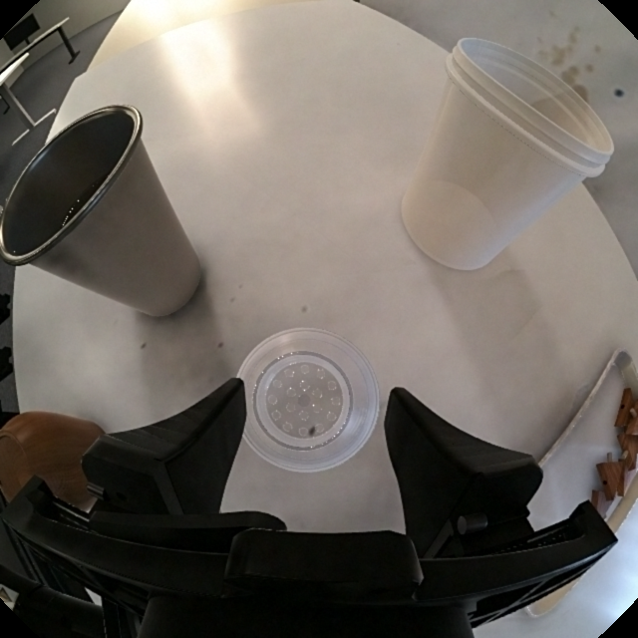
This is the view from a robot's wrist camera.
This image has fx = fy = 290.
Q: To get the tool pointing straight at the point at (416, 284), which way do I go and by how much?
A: Right by 7.0cm, up by 3.2cm
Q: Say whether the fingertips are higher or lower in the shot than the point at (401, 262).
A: Lower
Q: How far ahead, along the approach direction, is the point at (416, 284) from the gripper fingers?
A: About 9.8cm
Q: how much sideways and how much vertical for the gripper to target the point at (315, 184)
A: Left by 0.3cm, up by 10.8cm
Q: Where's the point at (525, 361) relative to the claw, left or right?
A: Right
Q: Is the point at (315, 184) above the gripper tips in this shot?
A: Yes
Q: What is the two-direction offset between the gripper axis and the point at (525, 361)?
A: Right by 16.3cm, down by 1.9cm
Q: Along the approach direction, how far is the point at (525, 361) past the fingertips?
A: About 6.8cm
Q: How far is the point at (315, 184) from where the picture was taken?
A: About 22.4cm
